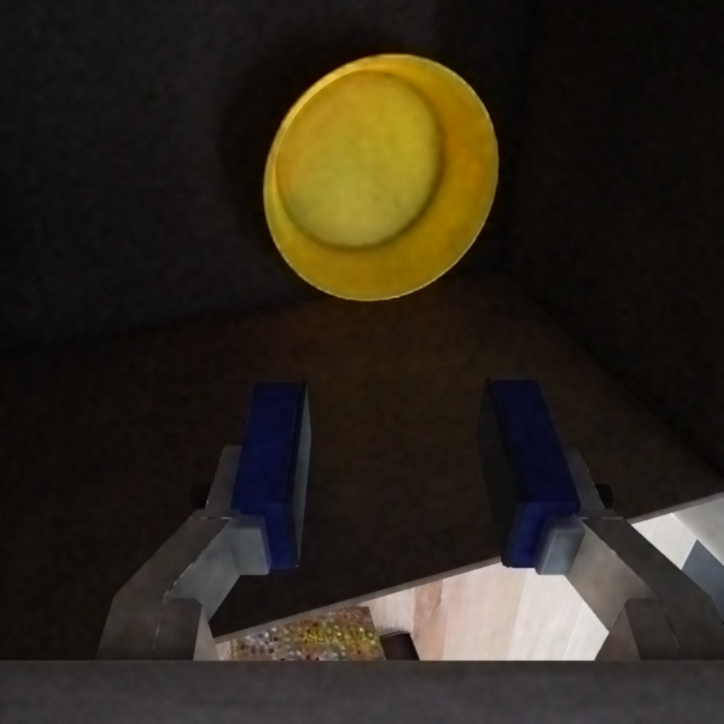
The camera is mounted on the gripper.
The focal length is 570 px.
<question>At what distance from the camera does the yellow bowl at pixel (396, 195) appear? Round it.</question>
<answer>Depth: 32cm.</answer>
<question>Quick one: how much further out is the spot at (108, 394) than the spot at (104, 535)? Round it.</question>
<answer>Estimated 7cm.</answer>
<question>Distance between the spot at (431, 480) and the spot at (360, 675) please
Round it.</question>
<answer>Roughly 16cm in a straight line.</answer>
